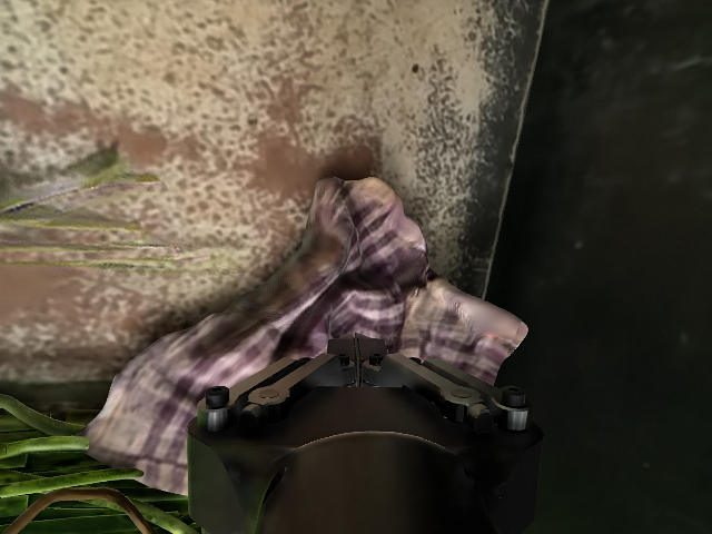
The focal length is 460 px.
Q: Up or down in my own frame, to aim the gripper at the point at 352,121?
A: For pointing at the point at 352,121, the required vertical shift in the tool frame is up.
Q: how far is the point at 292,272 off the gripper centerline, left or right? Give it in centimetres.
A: Roughly 3.2cm to the left for the point at 292,272.
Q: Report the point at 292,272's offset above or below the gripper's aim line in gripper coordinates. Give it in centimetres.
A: The gripper's vertical error to the point at 292,272, expressed in its own frame, is 3.1cm up.
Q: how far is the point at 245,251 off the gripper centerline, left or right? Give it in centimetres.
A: Roughly 5.6cm to the left for the point at 245,251.
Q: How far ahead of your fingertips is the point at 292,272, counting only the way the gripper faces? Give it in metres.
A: 0.012m from the fingertips.
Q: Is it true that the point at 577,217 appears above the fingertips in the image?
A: Yes.
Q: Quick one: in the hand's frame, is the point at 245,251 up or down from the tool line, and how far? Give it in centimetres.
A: The up/down offset of the point at 245,251 from the tool axis, in the tool frame, is 4.2cm up.
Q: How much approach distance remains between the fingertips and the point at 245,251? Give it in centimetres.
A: Around 1.3cm to go.
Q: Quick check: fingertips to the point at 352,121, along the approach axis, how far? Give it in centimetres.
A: 3.9cm.
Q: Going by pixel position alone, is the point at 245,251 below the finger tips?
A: No.
